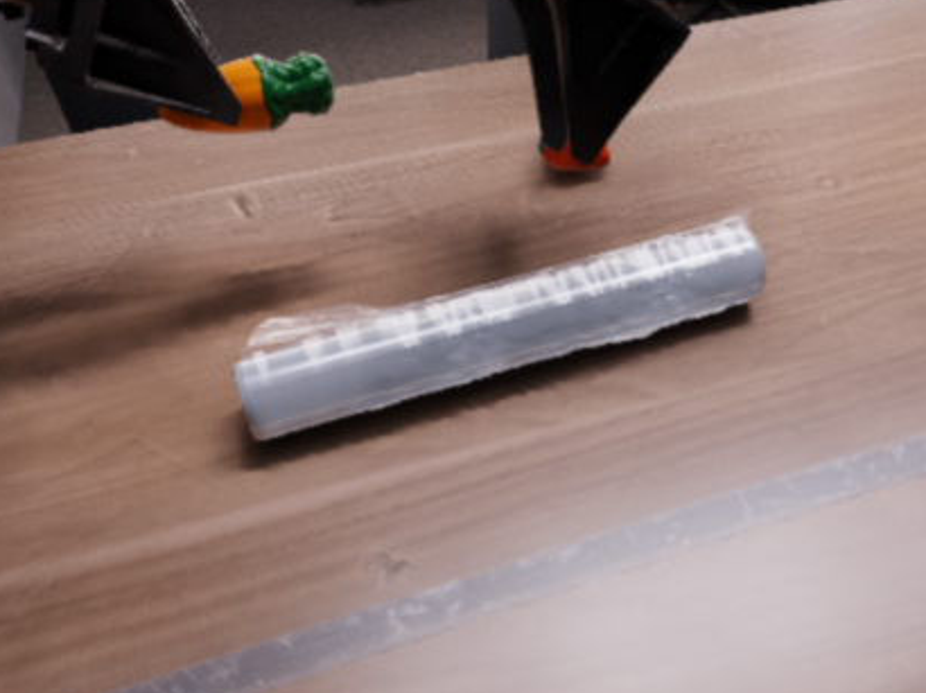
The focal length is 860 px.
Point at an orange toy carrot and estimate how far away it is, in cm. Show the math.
Pixel: (276, 91)
Opposite edges: (240, 58), (250, 132)
Apparent span = sqrt((250 - 240)**2 + (132 - 58)**2) = 75 px
Actual span ~ 3.8 cm
Distance = focal length * actual span / apparent span = 860 * 3.8 / 75 = 43.6 cm
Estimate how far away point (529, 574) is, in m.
0.406
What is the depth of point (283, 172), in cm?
62.7
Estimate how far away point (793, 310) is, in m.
0.521
